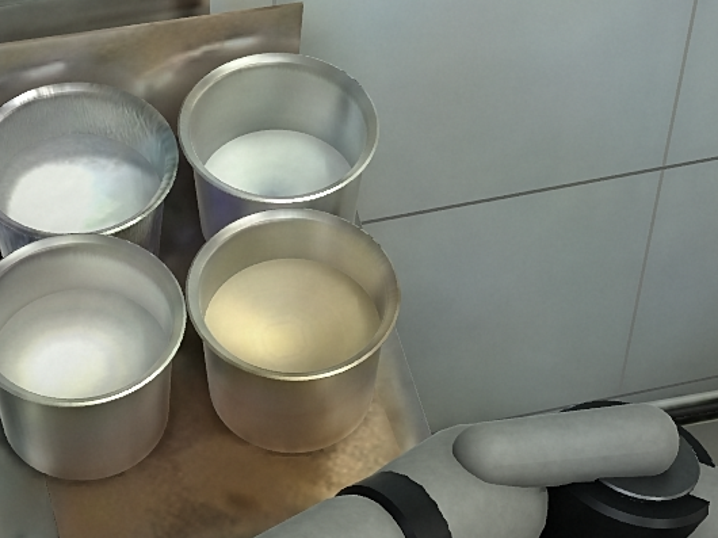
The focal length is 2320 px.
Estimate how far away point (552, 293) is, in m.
1.861
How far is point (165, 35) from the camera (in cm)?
145.0
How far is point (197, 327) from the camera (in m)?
1.327
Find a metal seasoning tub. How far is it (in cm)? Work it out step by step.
Location: (94, 342)
Endpoints: (42, 238), (135, 464)
Size in the image = sqrt((135 - 42)**2 + (464 - 238)**2) = 244 px
Real size ~ 14.3 cm
Distance = focal length * real size / size in the image = 2320 * 14.3 / 244 = 136.0 cm
